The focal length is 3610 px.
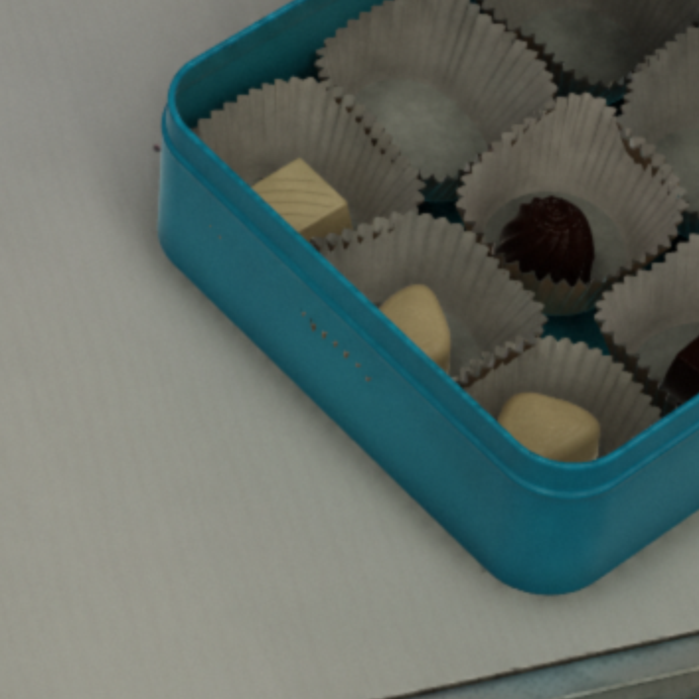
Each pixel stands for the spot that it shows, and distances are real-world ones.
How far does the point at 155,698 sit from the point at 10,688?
0.039m

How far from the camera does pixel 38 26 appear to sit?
113.0 cm

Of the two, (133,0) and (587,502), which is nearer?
(587,502)

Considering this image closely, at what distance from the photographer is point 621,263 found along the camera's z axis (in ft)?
3.552

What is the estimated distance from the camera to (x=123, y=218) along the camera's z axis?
42.70 inches

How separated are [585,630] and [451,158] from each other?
6.77 inches

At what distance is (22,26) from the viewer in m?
1.130

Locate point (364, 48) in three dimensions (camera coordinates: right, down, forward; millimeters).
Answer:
(5, -92, 1105)

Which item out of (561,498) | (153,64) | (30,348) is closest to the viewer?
(561,498)

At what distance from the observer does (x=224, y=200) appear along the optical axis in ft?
3.372

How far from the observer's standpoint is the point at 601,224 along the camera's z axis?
1.092 metres

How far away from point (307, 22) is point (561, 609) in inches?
7.76

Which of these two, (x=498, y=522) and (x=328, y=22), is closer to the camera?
(x=498, y=522)

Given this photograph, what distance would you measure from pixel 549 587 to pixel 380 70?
0.195 m

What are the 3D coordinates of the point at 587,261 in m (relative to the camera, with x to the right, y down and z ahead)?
(0.071, -0.026, 1.071)

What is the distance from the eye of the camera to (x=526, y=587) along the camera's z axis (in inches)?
39.71

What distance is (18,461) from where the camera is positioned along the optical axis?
3.369ft
